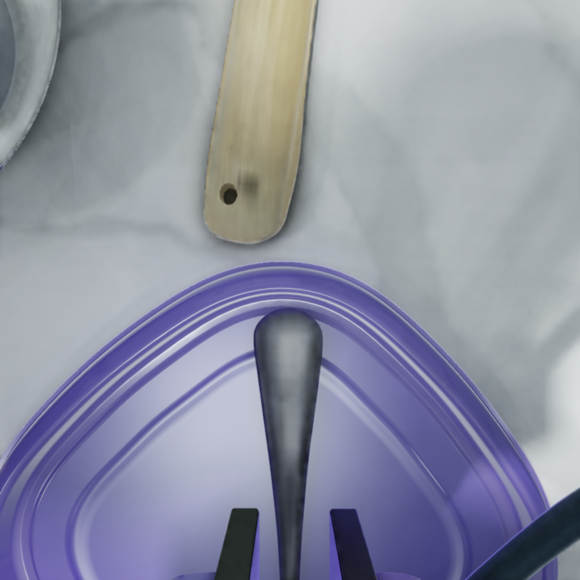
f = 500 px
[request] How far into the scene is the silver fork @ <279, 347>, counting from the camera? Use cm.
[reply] around 16.1 centimetres
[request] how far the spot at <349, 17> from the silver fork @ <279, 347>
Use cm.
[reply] around 11.0 centimetres
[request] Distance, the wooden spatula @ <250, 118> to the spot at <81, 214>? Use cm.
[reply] around 6.4 centimetres
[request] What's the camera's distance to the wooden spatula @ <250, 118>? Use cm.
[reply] around 15.7 centimetres
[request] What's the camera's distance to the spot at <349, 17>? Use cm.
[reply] around 16.5 centimetres
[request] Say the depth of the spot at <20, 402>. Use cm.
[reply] around 16.8 centimetres
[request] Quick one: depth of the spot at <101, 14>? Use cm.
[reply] around 16.4 centimetres
